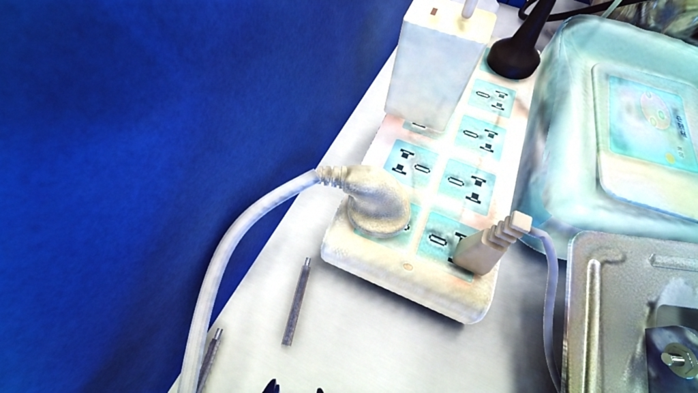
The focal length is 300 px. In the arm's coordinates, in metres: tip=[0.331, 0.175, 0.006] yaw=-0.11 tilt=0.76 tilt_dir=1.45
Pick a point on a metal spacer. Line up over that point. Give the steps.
Metal spacer: pixel (295, 305)
Spot straight below the gripper: (310, 386)
Offset right in the picture ≈ -0.008 m
Offset up in the picture ≈ 0.040 m
Picture right, in the arm's axes = (cos(yaw), sin(yaw)) = (cos(-0.11), sin(-0.11)) = (0.994, -0.110)
Picture up, in the arm's axes = (-sin(yaw), cos(yaw)) = (0.110, 0.994)
Move = offset right · picture right + offset up · picture up = -0.008 · (0.994, -0.110) + 0.040 · (0.110, 0.994) = (-0.004, 0.041) m
Goal = tip + move = (0.331, 0.175) + (-0.004, 0.041) = (0.327, 0.216) m
Distance to move = √((-0.004)² + 0.041²) = 0.041 m
Already lined up (within 0.02 m)? 0.041 ≥ 0.02, so no
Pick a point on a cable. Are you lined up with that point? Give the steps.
Cable: pixel (547, 322)
Spot straight below the gripper: (310, 386)
Offset right in the picture ≈ 0.116 m
Offset up in the picture ≈ 0.025 m
Picture right, in the arm's axes = (cos(yaw), sin(yaw)) = (cos(-0.11), sin(-0.11)) = (0.994, -0.110)
Picture up, in the arm's axes = (-sin(yaw), cos(yaw)) = (0.110, 0.994)
Move = offset right · picture right + offset up · picture up = 0.116 · (0.994, -0.110) + 0.025 · (0.110, 0.994) = (0.118, 0.012) m
Goal = tip + move = (0.331, 0.175) + (0.118, 0.012) = (0.449, 0.187) m
Distance to move = √(0.118² + 0.012²) = 0.119 m
Lined up (within 0.02 m)? 0.119 ≥ 0.02, so no
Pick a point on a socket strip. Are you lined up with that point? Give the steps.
Socket strip: pixel (444, 164)
Spot straight below the gripper: (310, 386)
Offset right in the picture ≈ 0.083 m
Offset up in the picture ≈ 0.119 m
Picture right, in the arm's axes = (cos(yaw), sin(yaw)) = (cos(-0.11), sin(-0.11)) = (0.994, -0.110)
Picture up, in the arm's axes = (-sin(yaw), cos(yaw)) = (0.110, 0.994)
Move = offset right · picture right + offset up · picture up = 0.083 · (0.994, -0.110) + 0.119 · (0.110, 0.994) = (0.096, 0.109) m
Goal = tip + move = (0.331, 0.175) + (0.096, 0.109) = (0.427, 0.284) m
Distance to move = √(0.096² + 0.109²) = 0.145 m
Lined up (within 0.02 m)? 0.145 ≥ 0.02, so no
